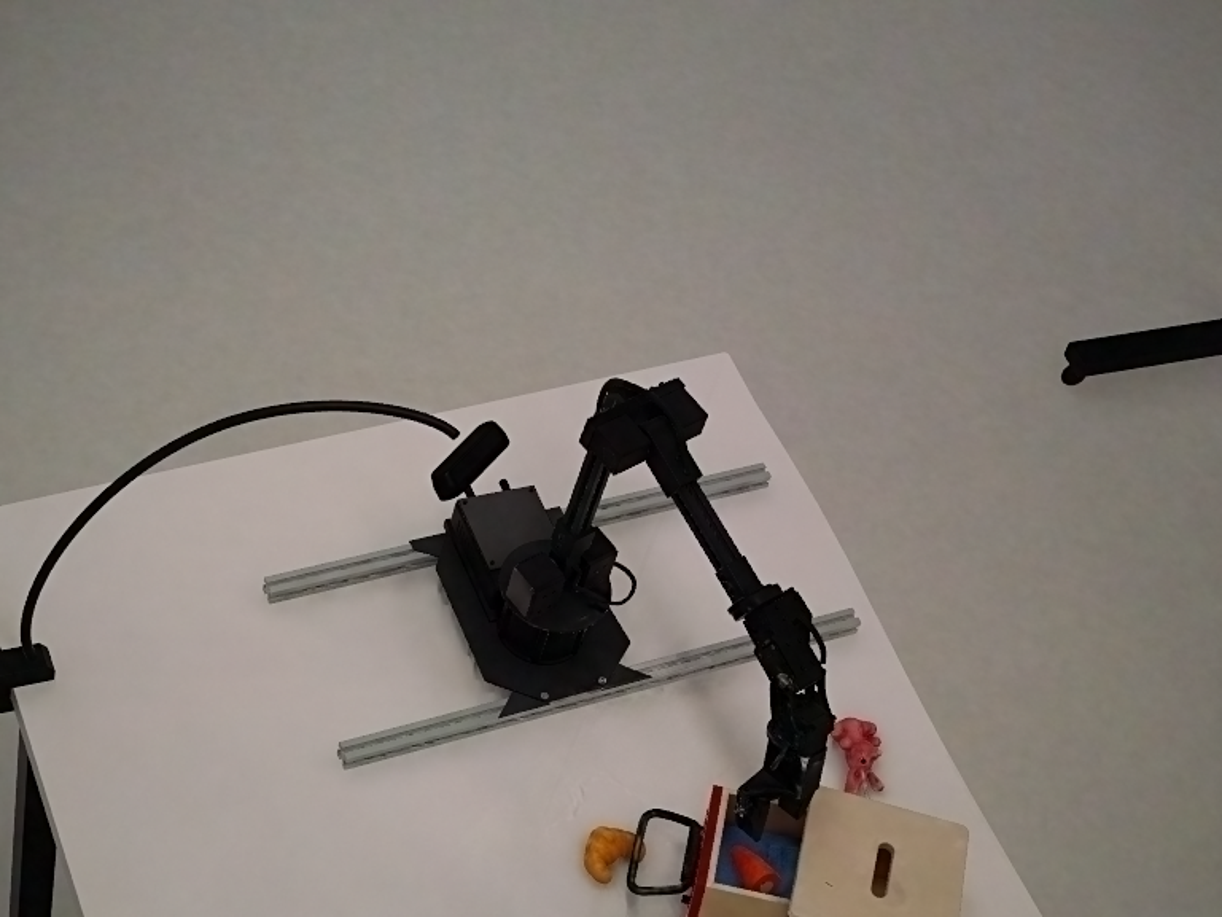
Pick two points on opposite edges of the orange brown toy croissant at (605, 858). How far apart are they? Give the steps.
True size ≈ 5.6 cm
Edges: (600, 883), (613, 827)
Size in the image = √((613 − 600)² + (883 − 827)²) = 57 px
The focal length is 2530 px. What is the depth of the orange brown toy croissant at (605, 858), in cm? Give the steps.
Distance from the camera = focal length × true size / size in the image = 2530 × 5.6 / 57 = 248.6 cm
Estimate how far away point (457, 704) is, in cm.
250.0
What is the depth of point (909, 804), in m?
2.532
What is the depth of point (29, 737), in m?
2.373
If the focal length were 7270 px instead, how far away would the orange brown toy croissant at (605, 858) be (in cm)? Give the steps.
Distance from the camera = focal length × true size / size in the image = 7270 × 5.6 / 57 = 714.2 cm
